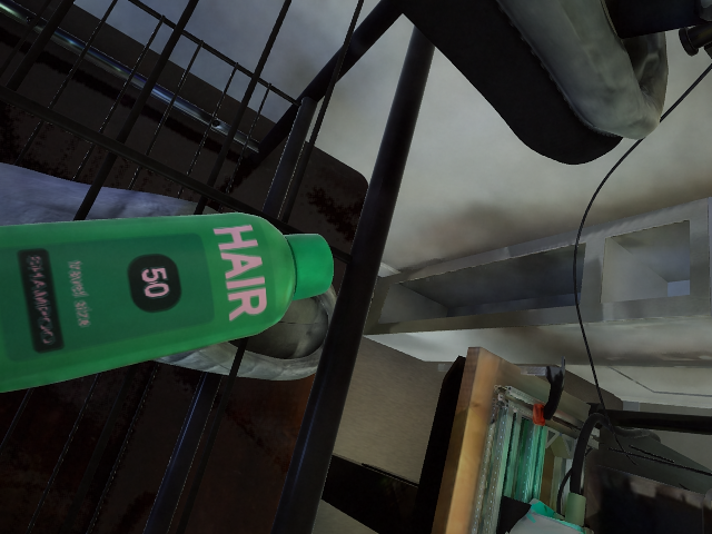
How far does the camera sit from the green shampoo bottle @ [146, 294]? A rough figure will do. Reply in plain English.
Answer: The camera is 11 cm from the green shampoo bottle @ [146, 294].
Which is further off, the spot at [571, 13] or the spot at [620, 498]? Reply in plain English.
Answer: The spot at [620, 498].
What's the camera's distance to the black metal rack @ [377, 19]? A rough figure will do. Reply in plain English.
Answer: 29 cm or so.
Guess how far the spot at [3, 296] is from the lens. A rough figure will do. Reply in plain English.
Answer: Depth: 9 cm.
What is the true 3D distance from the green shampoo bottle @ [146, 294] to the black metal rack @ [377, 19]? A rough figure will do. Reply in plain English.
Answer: Approximately 26 cm.
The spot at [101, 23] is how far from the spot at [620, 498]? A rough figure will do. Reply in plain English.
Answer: Roughly 103 cm in a straight line.
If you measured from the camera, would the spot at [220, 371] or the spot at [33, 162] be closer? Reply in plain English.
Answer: The nearer one is the spot at [220, 371].
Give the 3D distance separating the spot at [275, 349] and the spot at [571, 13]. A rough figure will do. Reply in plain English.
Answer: Straight line: 26 cm.
